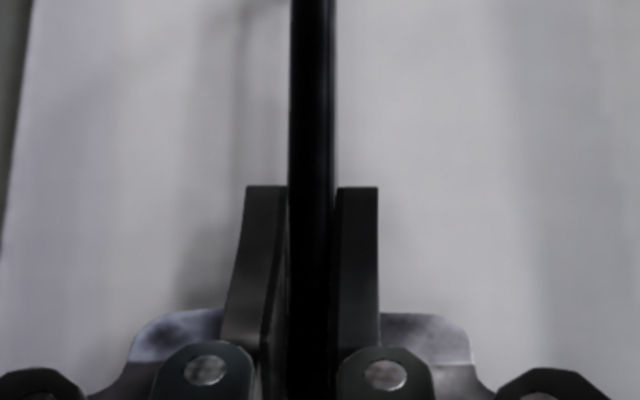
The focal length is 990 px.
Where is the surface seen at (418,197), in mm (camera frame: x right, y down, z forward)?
(18, 0, 182)

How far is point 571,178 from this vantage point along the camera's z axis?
6.96 inches

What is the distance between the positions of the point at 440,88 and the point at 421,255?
3.4cm

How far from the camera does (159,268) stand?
18.8 cm

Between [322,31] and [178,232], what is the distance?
0.169 ft

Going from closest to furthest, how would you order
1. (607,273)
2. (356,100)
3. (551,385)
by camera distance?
(551,385) → (607,273) → (356,100)

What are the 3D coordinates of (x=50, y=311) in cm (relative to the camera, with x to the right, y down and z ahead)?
(-5.1, 2.1, 19.0)

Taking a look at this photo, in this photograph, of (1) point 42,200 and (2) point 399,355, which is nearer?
(2) point 399,355

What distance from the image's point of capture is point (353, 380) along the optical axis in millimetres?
118

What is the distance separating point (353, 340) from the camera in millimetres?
127

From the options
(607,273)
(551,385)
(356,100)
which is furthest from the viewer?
(356,100)

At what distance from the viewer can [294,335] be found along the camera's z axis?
0.477ft

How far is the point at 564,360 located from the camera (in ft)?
0.55

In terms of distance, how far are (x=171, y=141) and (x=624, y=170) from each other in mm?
87

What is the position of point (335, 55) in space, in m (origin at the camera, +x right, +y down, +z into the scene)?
(0.003, -0.024, 0.163)

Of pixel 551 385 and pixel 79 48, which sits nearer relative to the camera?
pixel 551 385

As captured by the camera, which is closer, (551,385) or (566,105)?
(551,385)

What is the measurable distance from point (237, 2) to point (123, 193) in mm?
46

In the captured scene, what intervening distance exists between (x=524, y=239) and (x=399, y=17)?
0.173 ft

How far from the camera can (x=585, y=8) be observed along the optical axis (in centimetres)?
18.8

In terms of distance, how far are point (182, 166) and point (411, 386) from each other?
0.09 metres

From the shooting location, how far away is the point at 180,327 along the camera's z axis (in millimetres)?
134

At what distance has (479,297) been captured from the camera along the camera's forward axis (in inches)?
6.82
